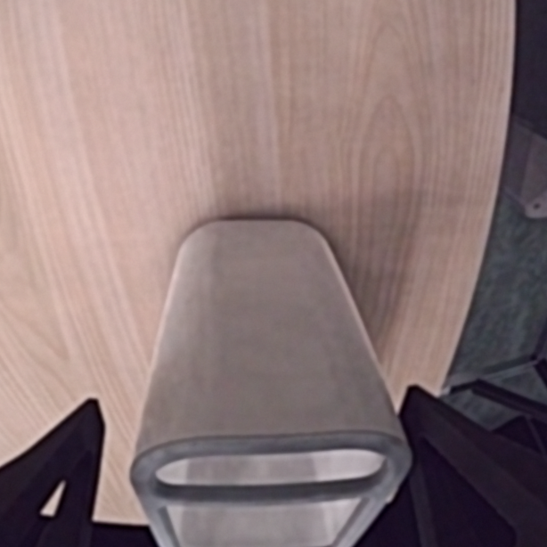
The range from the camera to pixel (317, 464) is 21.1 cm.
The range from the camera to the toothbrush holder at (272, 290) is 13.6 cm.
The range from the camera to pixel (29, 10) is 11.8 cm.
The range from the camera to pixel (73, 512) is 8.9 cm.
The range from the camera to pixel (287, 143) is 16.4 cm.
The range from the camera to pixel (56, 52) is 13.0 cm.
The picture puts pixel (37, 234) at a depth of 17.7 cm.
